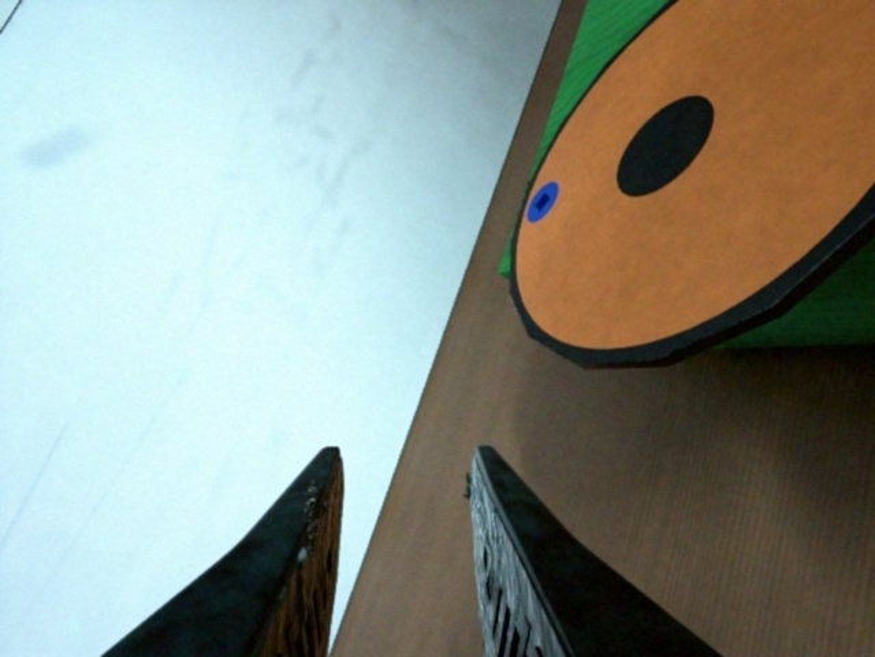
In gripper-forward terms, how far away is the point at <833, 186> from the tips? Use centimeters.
about 3.0 centimeters
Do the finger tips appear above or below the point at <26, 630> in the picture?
above
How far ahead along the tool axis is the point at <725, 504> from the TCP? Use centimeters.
about 5.8 centimeters
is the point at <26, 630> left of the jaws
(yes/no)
yes
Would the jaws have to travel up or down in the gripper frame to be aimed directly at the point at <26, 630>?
down
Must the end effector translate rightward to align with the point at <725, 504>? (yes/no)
yes
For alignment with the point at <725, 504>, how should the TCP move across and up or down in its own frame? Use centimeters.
11.5 centimeters to the right, 7.9 centimeters down
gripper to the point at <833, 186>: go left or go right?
right
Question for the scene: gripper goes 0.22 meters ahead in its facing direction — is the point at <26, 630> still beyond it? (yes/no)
no
